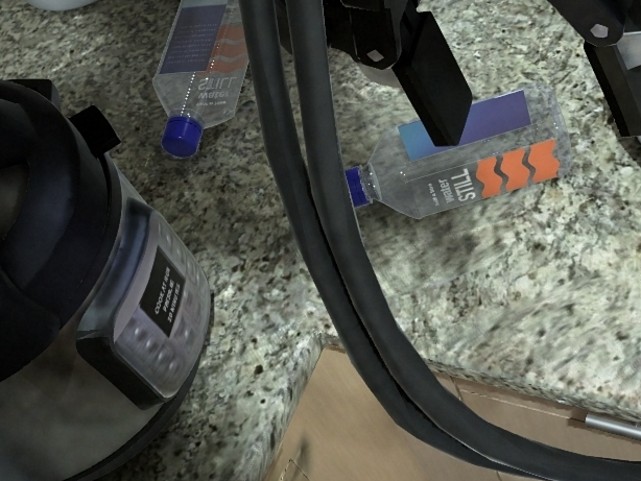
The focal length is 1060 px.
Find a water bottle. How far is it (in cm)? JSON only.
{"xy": [410, 167], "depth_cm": 80.1}
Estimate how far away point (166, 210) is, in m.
0.91
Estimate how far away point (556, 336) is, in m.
0.76
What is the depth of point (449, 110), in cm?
31.7
